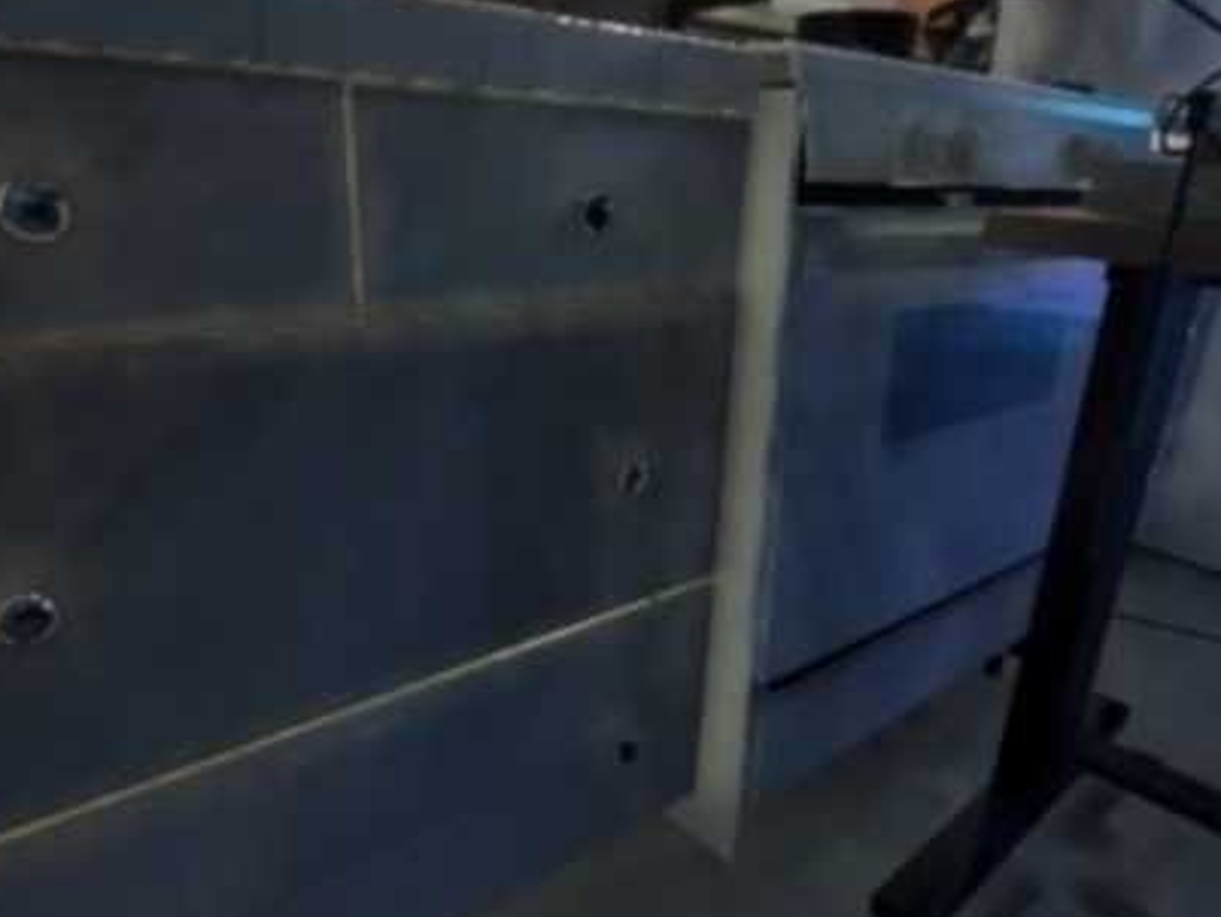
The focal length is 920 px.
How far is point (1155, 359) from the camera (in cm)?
68.2
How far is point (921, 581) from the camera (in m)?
1.20
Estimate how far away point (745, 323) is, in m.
0.90
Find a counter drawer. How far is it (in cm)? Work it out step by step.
Pixel: (110, 189)
Edges: (133, 60), (133, 339)
Apparent size = 339 − 60 = 279 px
Actual size ≈ 15.3 cm
Depth = focal length × actual size ÷ apparent size = 920 × 15.3 ÷ 279 = 50.5 cm
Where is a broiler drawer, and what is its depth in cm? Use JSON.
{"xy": [903, 663], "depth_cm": 124.0}
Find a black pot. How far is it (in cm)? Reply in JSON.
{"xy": [833, 28], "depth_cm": 130.3}
